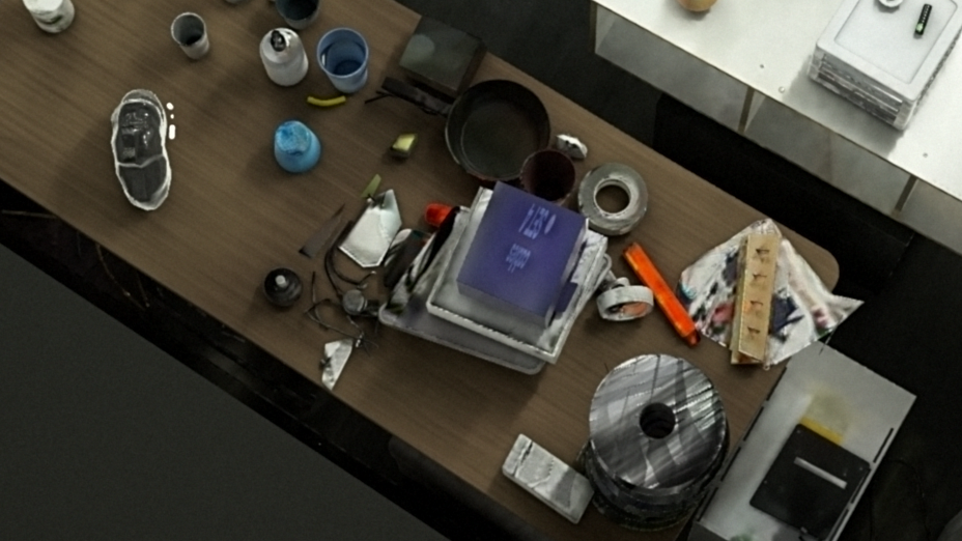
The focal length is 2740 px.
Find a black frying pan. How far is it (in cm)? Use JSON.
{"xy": [502, 124], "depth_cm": 459.7}
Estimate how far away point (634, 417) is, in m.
4.043
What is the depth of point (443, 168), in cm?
459.1
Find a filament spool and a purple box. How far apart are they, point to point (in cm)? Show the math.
Filament spool: pixel (675, 379), depth ≈ 405.3 cm
Purple box: pixel (522, 231), depth ≈ 429.3 cm
Gap in the image plane ≈ 29.4 cm
Depth gap = 429.3 − 405.3 = 24.0 cm
Total distance = √(gap in the image plane² + depth gap²) = √(29.4² + 24.0²) = 38.0 cm
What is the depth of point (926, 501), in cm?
507.8
